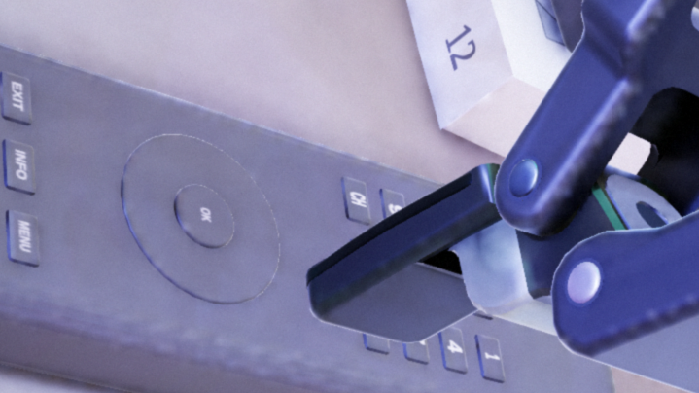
Input: Is pixel (262, 120) further back in the scene than pixel (246, 345)? (yes/no)
Output: Yes
Input: What's the straight distance from pixel (468, 139) over to pixel (542, 85)?
Output: I'd say 2.1 cm.
Input: Not the pixel distance, the real one: how far is pixel (262, 120) from pixel (651, 174)?
Output: Straight line: 14.1 cm.
